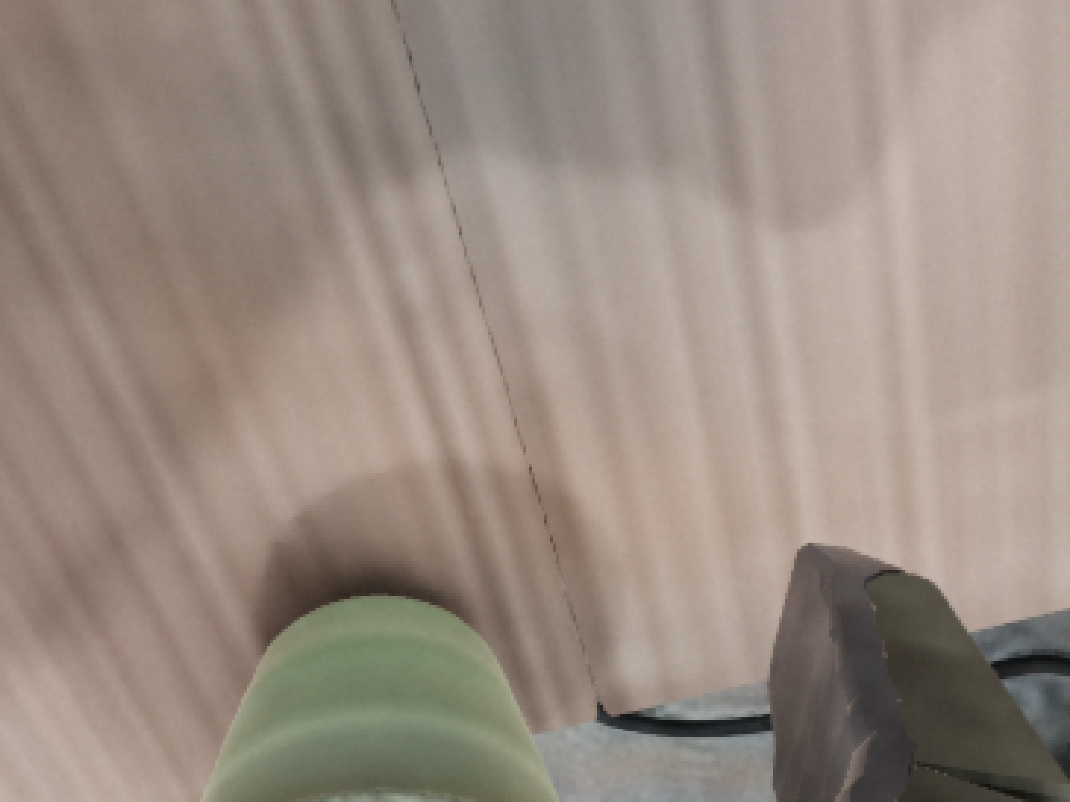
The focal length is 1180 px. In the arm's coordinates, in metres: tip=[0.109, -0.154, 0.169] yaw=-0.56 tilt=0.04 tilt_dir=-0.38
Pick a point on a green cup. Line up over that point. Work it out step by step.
Green cup: at (374, 777)
Going straight down, the gripper lands at: (369, 300)
Offset right in the picture ≈ 0.000 m
Offset up in the picture ≈ -0.054 m
Picture right, in the arm's axes = (cos(yaw), sin(yaw)) = (cos(-0.56), sin(-0.56)) = (0.847, -0.531)
Picture up, in the arm's axes = (-sin(yaw), cos(yaw)) = (0.531, 0.847)
Move = offset right * picture right + offset up * picture up = 0.000 * (0.847, -0.531) + (-0.054) * (0.531, 0.847) = (-0.029, -0.046) m
New position = tip + move = (0.109, -0.154) + (-0.029, -0.046) = (0.080, -0.200) m
Distance to move = sqrt((-0.029)^2 + (-0.046)^2) = 0.054 m
Lined up to begin with (within 0.02 m)? 0.054 >= 0.02, so no
